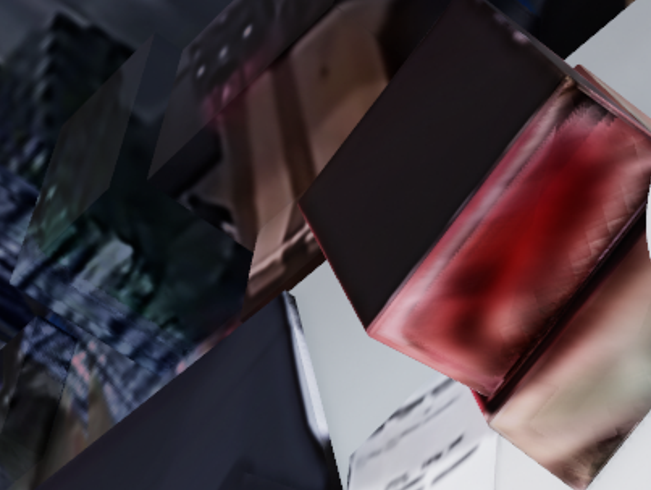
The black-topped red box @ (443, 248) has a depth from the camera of 0.970 m.
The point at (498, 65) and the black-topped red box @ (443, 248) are 0.109 m apart.
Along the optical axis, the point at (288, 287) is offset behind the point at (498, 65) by 1.723 m.
